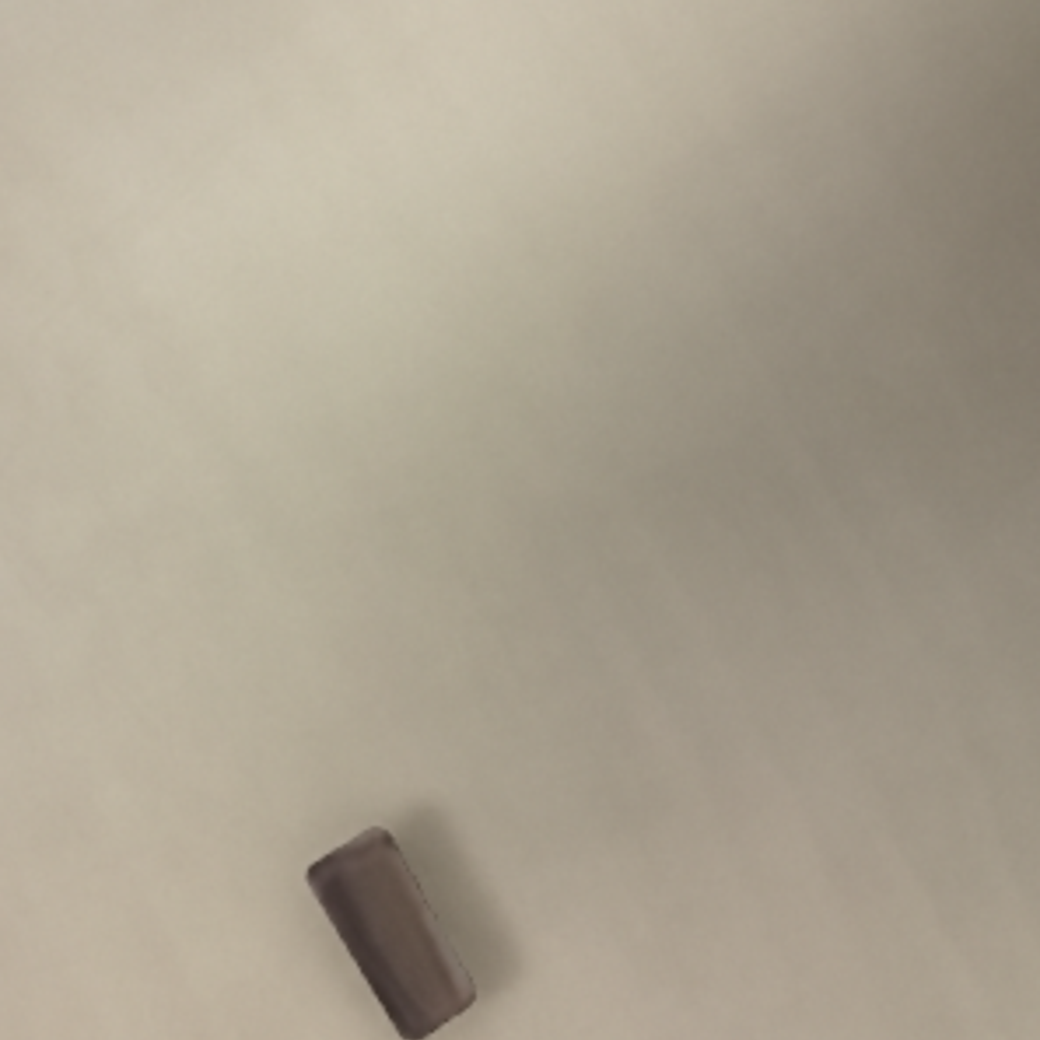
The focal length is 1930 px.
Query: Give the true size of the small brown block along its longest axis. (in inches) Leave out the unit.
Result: 0.8
